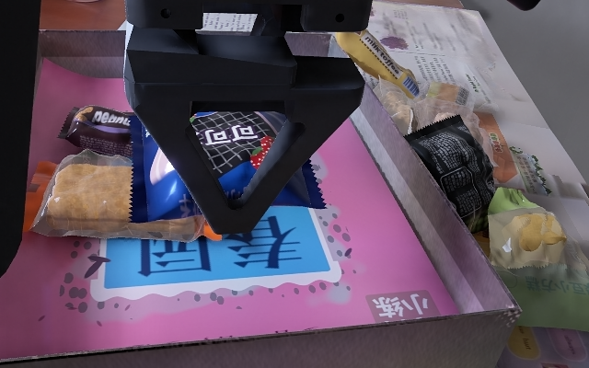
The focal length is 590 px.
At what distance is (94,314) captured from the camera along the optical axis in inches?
10.44

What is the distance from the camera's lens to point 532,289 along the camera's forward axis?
314 millimetres

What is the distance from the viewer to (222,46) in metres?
0.165

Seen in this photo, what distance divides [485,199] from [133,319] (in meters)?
0.212

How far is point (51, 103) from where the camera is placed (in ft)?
1.311

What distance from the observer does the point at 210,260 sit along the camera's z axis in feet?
0.986

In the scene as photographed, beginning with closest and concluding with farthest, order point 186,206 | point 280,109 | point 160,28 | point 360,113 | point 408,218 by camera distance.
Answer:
1. point 160,28
2. point 280,109
3. point 186,206
4. point 408,218
5. point 360,113

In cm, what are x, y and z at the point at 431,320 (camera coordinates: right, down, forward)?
(5.5, 5.5, 23.8)

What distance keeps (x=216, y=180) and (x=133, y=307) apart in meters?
0.102

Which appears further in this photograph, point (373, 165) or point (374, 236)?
point (373, 165)

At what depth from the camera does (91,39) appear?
444 millimetres

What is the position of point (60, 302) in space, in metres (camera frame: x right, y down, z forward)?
(-0.106, 0.054, 0.268)

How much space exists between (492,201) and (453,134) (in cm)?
4.7

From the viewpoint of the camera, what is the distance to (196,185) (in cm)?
19.6

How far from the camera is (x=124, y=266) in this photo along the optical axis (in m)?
0.291

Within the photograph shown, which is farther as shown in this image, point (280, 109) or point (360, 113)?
point (360, 113)

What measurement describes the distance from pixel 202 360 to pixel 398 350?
0.266ft

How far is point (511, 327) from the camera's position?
254mm

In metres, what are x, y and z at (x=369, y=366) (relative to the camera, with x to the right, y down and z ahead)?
(0.032, 0.077, 0.248)

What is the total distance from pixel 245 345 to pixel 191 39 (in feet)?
0.387

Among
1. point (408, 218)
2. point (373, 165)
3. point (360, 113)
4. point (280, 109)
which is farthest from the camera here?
point (360, 113)

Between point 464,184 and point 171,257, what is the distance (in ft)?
0.568
